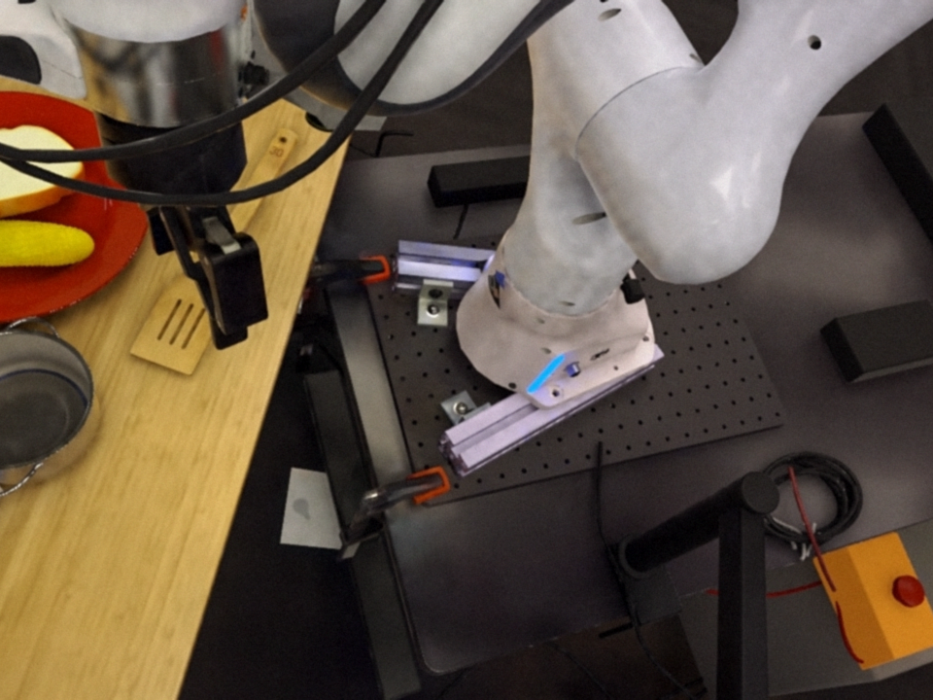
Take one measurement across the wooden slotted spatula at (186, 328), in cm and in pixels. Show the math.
Real span ~ 6.1 cm
Edge pixels: (151, 310), (209, 341)
Span in pixels = sqrt((209 - 151)**2 + (341 - 310)**2) = 66 px
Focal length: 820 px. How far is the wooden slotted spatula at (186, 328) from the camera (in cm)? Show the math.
Depth = focal length * real span / span in pixels = 820 * 6.1 / 66 = 75.8 cm
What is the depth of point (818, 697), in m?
1.601
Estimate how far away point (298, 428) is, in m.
1.611
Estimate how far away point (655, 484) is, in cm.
91.4
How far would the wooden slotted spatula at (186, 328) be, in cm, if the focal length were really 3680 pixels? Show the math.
Depth = focal length * real span / span in pixels = 3680 * 6.1 / 66 = 340.1 cm
